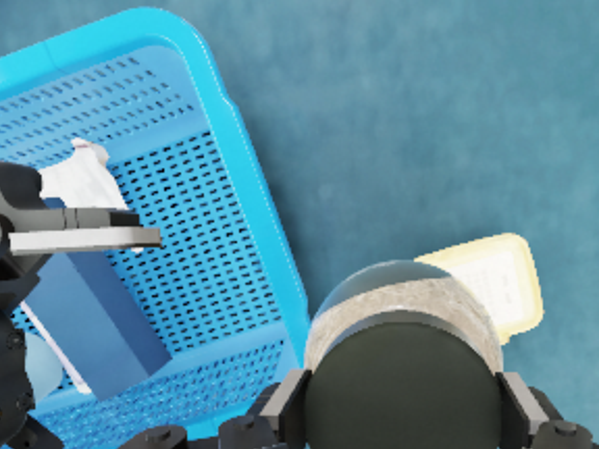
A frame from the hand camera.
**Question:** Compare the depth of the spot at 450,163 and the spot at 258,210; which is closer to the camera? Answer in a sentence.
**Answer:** The nearer to the camera, of the spot at 450,163 and the spot at 258,210, is the spot at 258,210.

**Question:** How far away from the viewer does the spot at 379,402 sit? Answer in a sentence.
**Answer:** The distance from the camera to the spot at 379,402 comes out to 0.129 meters.

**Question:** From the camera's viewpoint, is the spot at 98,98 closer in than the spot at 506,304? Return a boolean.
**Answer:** False

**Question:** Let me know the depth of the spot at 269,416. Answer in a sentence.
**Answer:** The distance from the camera to the spot at 269,416 comes out to 0.114 meters.

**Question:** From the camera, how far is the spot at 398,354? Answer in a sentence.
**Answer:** The distance between the lens and the spot at 398,354 is 0.127 meters.

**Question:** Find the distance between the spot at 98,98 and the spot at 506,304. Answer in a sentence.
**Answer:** In the real scene, the spot at 98,98 and the spot at 506,304 are separated by 0.315 meters, point to point.

